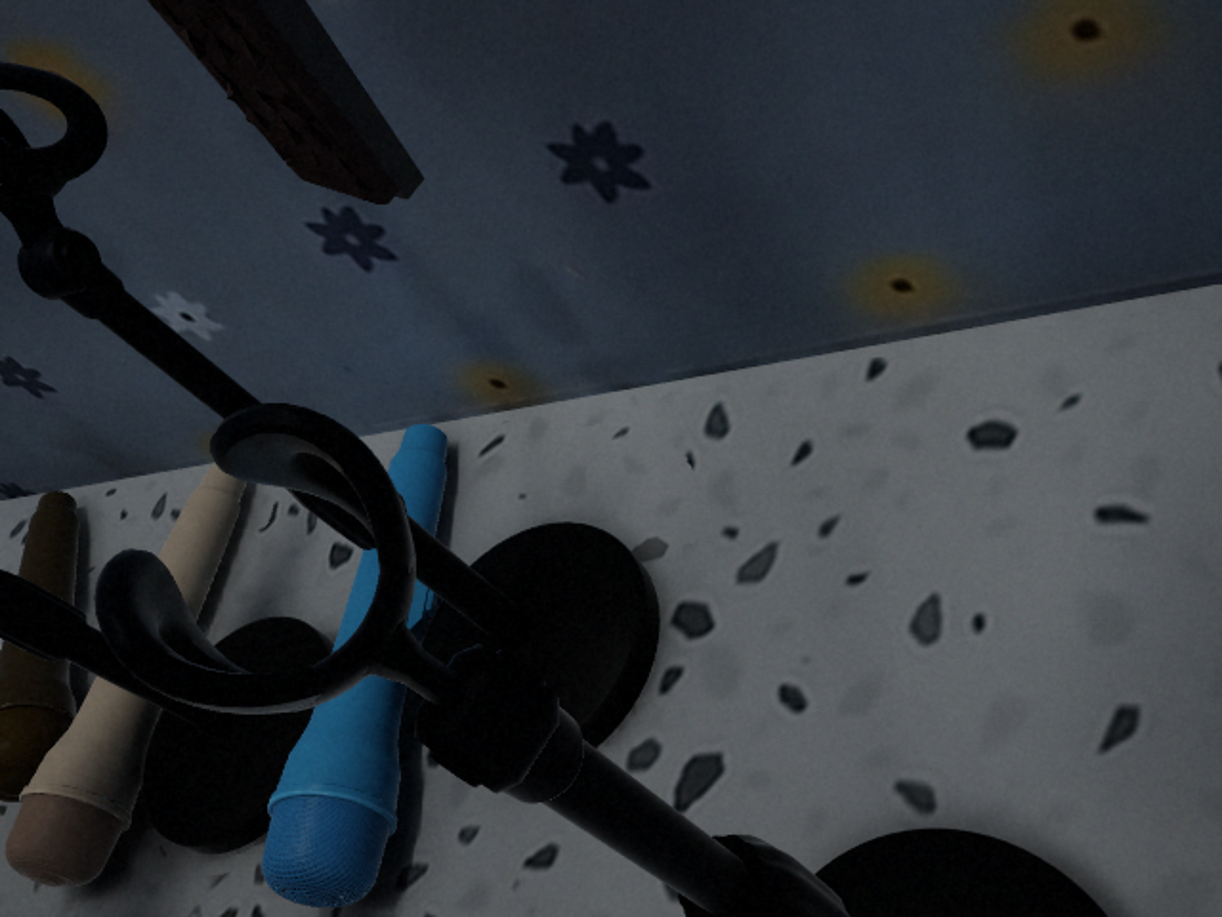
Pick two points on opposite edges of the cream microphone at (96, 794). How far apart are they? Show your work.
True span ~ 4.8 cm
Endpoints: (42, 762), (131, 816)
Apparent span = sqrt((131 - 42)**2 + (816 - 762)**2) = 104 px
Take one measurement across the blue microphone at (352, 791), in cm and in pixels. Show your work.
True span ~ 4.6 cm
Endpoints: (279, 784), (396, 796)
Apparent span = sqrt((396 - 279)**2 + (796 - 784)**2) = 118 px
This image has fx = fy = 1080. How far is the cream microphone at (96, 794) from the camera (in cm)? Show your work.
Depth = focal length * true span / apparent span = 1080 * 4.8 / 104 = 49.8 cm
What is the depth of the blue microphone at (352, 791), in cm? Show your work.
Depth = focal length * true span / apparent span = 1080 * 4.6 / 118 = 42.1 cm
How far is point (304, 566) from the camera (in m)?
0.57
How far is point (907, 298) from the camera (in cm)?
44.2
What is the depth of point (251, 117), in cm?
13.0
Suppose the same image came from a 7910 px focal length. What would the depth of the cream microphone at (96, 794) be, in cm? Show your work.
Depth = focal length * true span / apparent span = 7910 * 4.8 / 104 = 365.1 cm
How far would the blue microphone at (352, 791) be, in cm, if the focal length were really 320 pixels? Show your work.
Depth = focal length * true span / apparent span = 320 * 4.6 / 118 = 12.5 cm
